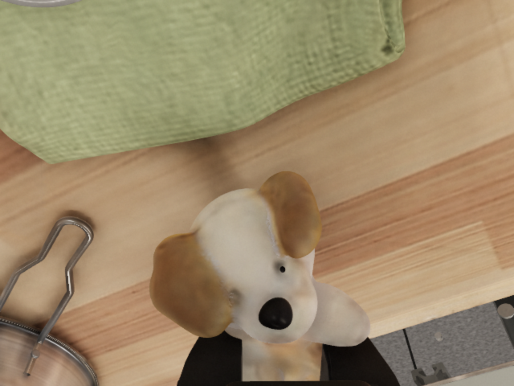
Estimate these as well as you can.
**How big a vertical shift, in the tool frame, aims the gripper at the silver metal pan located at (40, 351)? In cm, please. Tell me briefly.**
Target offset 3 cm down.

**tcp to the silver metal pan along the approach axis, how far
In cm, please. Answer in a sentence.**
It's 3 cm.

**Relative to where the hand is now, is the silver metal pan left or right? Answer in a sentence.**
I'd say left.

